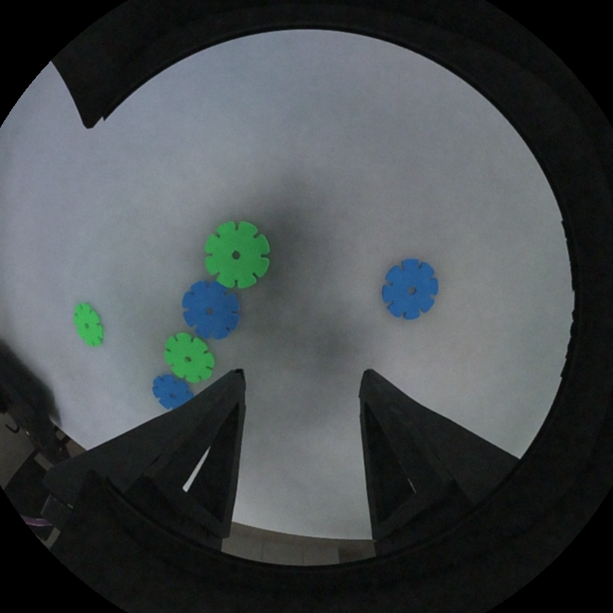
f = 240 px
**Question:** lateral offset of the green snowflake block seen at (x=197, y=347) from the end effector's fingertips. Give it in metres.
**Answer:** 0.060 to the left

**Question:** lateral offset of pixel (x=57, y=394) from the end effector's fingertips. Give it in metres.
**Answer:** 0.264 to the left

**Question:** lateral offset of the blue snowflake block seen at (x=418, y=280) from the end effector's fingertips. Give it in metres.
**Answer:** 0.060 to the right

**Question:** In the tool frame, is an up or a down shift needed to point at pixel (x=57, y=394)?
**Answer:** down

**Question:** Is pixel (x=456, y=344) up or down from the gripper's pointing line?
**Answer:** down

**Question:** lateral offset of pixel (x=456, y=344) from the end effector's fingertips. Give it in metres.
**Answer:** 0.097 to the right

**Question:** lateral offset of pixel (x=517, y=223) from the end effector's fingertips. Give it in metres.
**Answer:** 0.137 to the right

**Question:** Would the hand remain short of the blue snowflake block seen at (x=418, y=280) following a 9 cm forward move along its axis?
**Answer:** No.

